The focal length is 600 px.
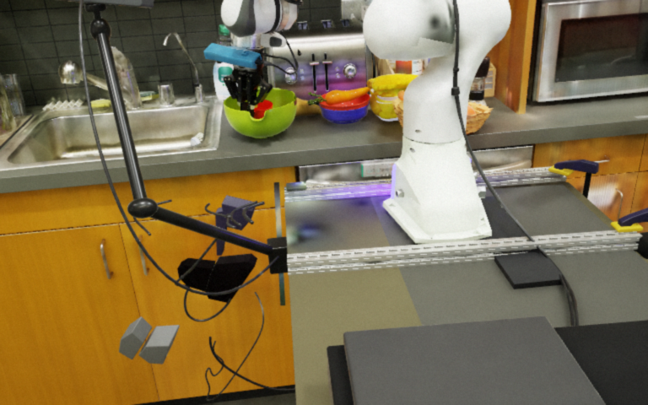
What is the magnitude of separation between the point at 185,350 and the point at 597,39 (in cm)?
139.6

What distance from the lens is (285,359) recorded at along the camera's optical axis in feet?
5.687

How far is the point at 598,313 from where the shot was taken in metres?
0.830

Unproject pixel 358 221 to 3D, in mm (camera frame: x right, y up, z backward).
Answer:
(63, -35, -1102)

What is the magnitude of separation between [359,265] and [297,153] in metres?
0.549

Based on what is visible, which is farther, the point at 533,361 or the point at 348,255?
the point at 348,255

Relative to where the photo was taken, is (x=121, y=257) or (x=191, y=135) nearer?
(x=121, y=257)

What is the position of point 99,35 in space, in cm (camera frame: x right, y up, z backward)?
(-32.4, 24.2, -86.8)

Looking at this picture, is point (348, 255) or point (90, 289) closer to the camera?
point (348, 255)

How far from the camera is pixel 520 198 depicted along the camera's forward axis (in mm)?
1163

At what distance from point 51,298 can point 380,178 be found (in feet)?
2.971

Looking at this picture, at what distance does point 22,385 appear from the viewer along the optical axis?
1.664 meters

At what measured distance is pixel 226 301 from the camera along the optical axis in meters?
1.268

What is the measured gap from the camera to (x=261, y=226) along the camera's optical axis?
60.51 inches

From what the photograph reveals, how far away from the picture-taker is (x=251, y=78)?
4.796ft

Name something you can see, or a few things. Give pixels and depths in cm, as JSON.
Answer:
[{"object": "blue bowl", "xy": [329, 116], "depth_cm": 157.9}]

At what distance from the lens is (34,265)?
1.509m

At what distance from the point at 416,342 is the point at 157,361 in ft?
2.209
